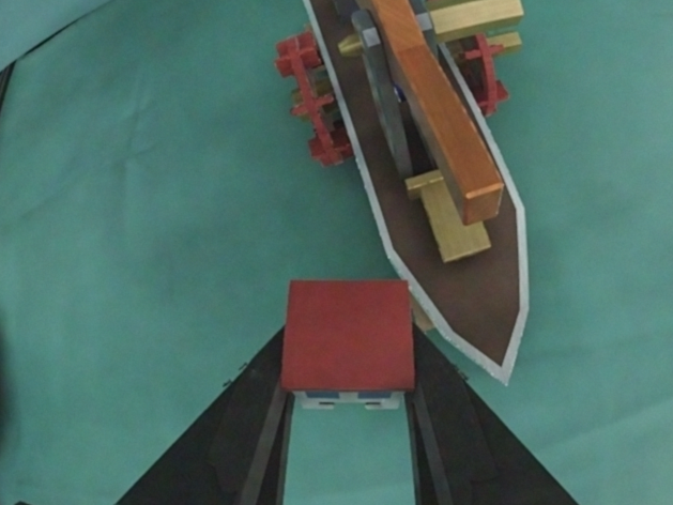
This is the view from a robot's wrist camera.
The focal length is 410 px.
the wheel at column 309, row 106 depth from viewpoint - 15.9 centimeters
estimated depth of the pin at column 501, row 3 - 8.6 centimeters
camera range to the beam at column 455, row 141 - 7.3 centimeters
